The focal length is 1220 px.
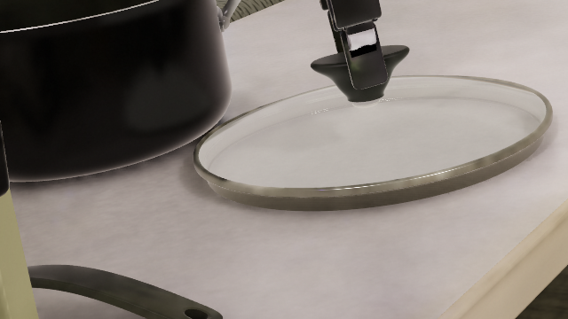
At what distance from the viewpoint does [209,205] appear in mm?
747

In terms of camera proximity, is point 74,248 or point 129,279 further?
point 74,248

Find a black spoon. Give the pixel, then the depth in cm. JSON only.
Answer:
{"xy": [139, 296], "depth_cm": 57.7}

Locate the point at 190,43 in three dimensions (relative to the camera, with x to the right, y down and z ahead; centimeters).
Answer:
(-6.5, -8.1, 84.8)

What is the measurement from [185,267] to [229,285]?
4.3 cm

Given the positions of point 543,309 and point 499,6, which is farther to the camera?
point 543,309

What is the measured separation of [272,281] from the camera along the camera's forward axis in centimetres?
62.0

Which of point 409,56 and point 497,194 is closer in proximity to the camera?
point 497,194

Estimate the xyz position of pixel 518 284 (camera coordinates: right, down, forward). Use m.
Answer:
(0.116, 0.062, 0.602)

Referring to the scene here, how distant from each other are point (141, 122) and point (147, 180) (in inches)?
1.62

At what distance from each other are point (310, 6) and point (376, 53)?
58.4 cm

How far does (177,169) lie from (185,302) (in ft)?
0.84

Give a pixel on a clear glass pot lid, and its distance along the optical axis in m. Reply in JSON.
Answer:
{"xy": [412, 116], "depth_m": 0.744}

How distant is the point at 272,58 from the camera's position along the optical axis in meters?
1.11

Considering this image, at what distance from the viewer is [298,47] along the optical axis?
3.712 ft

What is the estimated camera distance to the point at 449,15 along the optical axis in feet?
3.81

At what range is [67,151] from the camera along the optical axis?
81.7 centimetres

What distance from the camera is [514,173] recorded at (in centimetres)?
71.6

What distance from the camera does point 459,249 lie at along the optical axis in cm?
62.1
